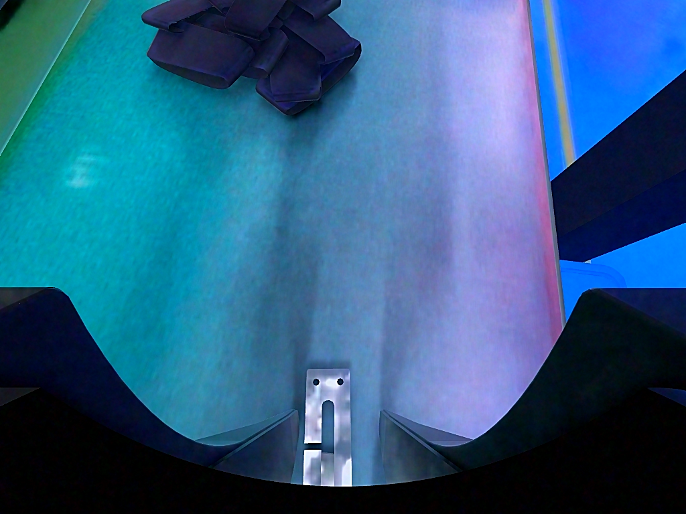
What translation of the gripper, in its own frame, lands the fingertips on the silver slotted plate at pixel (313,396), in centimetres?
left by 1, then up by 1, then forward by 1
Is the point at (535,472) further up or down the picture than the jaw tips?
down
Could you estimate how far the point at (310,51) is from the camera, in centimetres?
17
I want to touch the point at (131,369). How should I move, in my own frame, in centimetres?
left by 9, then up by 1, then forward by 1
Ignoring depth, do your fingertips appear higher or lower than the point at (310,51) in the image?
lower
